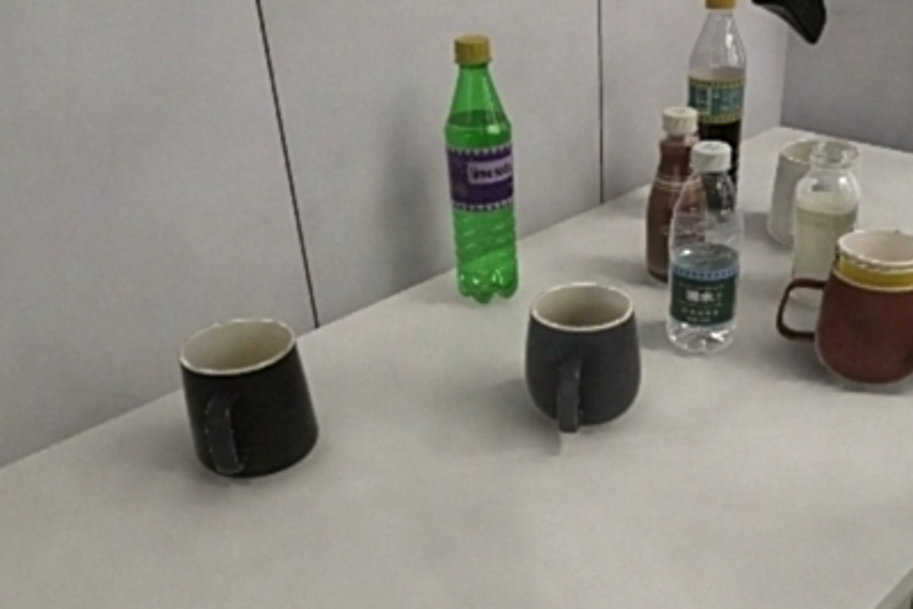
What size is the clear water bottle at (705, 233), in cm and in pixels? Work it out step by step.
True size ≈ 17.6 cm
Edge pixels: (697, 351), (713, 141)
Size in the image = √((713 - 697)² + (351 - 141)²) = 211 px
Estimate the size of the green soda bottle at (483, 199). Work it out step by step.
True size ≈ 23.9 cm
Edge pixels: (468, 34), (493, 300)
Size in the image = √((493 - 468)² + (300 - 34)²) = 267 px
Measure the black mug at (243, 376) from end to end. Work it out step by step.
True size ≈ 12.3 cm
Edge pixels: (232, 321), (263, 476)
Size in the image = √((263 - 232)² + (476 - 321)²) = 158 px
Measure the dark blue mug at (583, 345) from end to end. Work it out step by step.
True size ≈ 11.7 cm
Edge pixels: (583, 282), (583, 426)
Size in the image = 426 - 282 = 144 px
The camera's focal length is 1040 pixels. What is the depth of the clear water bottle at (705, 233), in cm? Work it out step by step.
Distance from the camera = focal length · true size / size in the image = 1040 · 17.6 / 211 = 86.7 cm
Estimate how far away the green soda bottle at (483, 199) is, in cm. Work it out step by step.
Distance from the camera = focal length · true size / size in the image = 1040 · 23.9 / 267 = 93.1 cm
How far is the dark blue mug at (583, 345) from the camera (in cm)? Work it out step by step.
Distance from the camera = focal length · true size / size in the image = 1040 · 11.7 / 144 = 84.5 cm
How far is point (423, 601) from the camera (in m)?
0.65
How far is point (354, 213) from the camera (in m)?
0.96
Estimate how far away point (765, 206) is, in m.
1.19
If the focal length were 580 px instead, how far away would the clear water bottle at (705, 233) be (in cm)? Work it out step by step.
Distance from the camera = focal length · true size / size in the image = 580 · 17.6 / 211 = 48.4 cm
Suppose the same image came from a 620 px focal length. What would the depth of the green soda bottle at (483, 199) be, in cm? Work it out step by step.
Distance from the camera = focal length · true size / size in the image = 620 · 23.9 / 267 = 55.5 cm
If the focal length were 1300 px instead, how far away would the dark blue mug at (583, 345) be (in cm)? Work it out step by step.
Distance from the camera = focal length · true size / size in the image = 1300 · 11.7 / 144 = 105.6 cm
